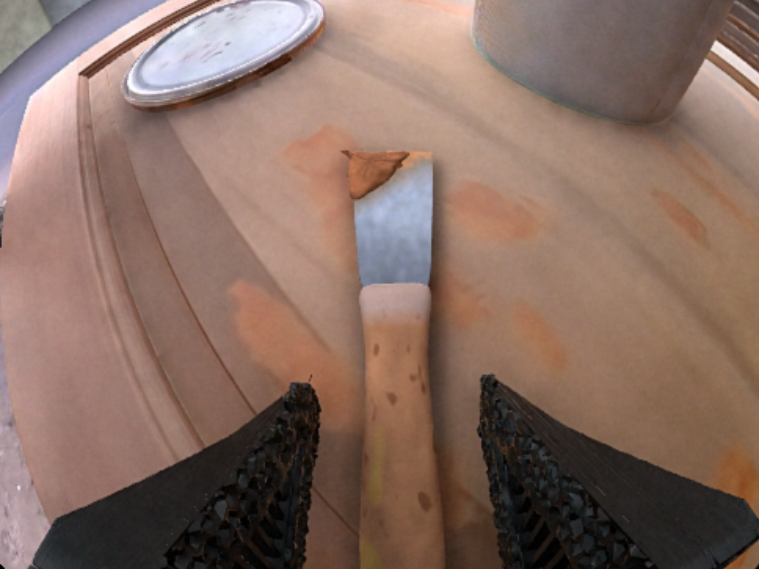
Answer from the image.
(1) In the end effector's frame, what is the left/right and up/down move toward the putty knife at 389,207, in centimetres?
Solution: Move 0.2 centimetres left and 3.9 centimetres up.
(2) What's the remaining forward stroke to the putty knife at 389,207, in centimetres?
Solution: 6.5 centimetres forward.
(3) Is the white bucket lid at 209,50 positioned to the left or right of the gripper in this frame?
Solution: Looks like left.
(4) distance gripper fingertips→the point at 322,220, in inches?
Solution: Around 3.2 inches, I'd say.
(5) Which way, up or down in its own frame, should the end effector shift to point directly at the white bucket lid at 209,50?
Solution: Go up.
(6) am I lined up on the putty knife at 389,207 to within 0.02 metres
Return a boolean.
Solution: False
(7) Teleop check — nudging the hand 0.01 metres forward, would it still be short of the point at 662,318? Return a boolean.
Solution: True
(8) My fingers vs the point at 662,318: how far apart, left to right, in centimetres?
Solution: Looks like 11.4 centimetres right.
